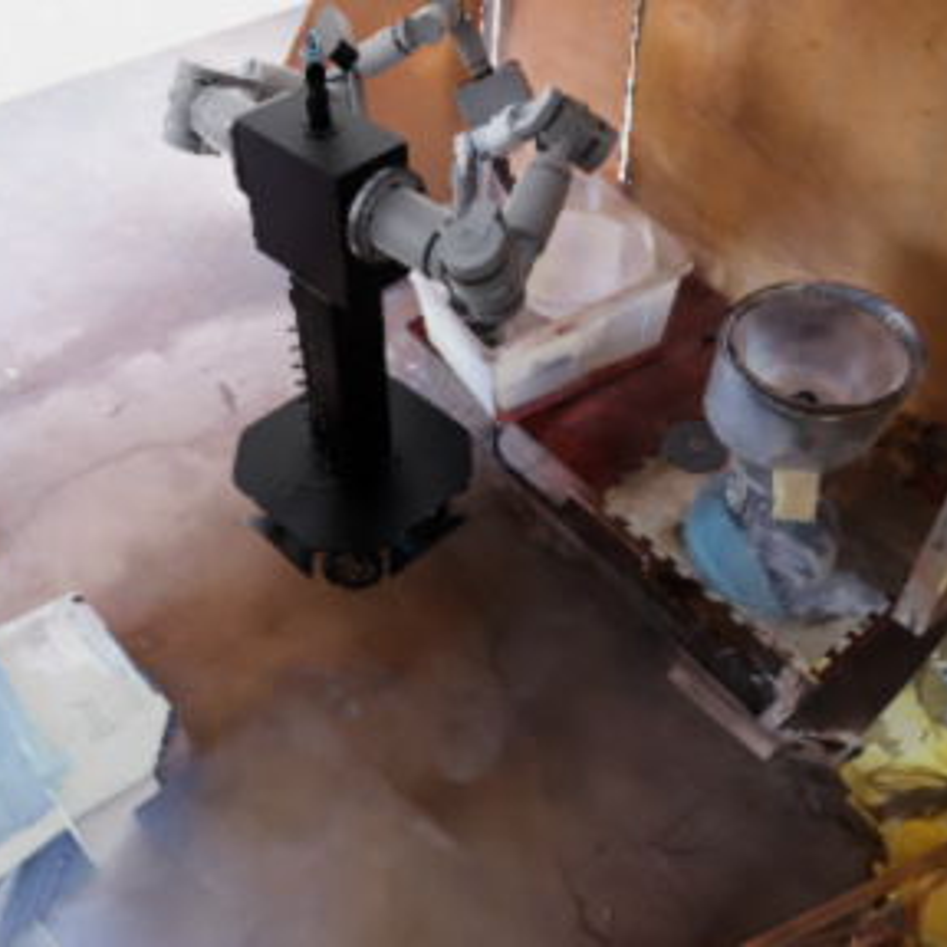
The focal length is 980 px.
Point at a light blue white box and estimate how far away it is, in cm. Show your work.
Pixel: (54, 702)
Edge pixels: (33, 611), (132, 785)
Size in the image = sqrt((132 - 33)^2 + (785 - 611)^2) = 200 px
Actual size: about 43.6 cm
Distance = focal length * actual size / size in the image = 980 * 43.6 / 200 = 213.6 cm
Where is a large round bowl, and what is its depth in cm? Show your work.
Pixel: (803, 356)
Edge pixels: (820, 295), (820, 406)
Size in the image = 406 - 295 = 111 px
Actual size: about 19.4 cm
Distance = focal length * actual size / size in the image = 980 * 19.4 / 111 = 171.3 cm
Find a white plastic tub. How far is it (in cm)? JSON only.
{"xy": [573, 360], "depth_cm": 228.6}
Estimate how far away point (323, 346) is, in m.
2.02
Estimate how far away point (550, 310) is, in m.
2.28
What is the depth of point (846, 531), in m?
2.06
